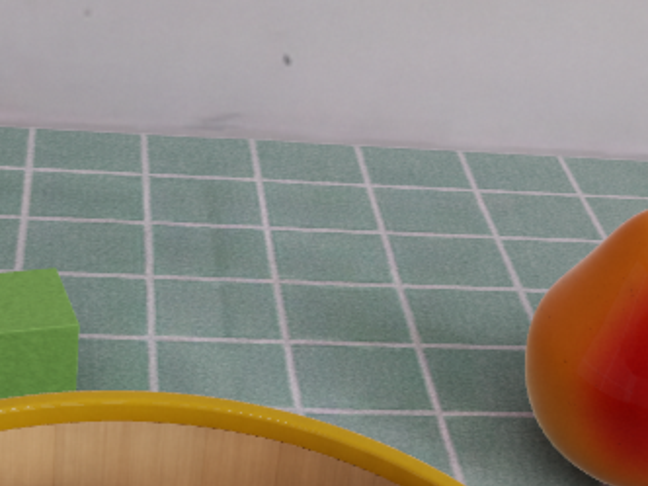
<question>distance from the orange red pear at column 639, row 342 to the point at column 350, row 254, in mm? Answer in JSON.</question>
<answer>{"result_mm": 165}</answer>
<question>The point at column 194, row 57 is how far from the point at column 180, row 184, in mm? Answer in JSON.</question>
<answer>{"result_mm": 64}</answer>
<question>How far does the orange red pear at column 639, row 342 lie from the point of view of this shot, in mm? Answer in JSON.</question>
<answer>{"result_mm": 431}</answer>
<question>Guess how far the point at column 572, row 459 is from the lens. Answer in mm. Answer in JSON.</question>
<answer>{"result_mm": 457}</answer>
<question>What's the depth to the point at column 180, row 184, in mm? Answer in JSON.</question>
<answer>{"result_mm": 605}</answer>
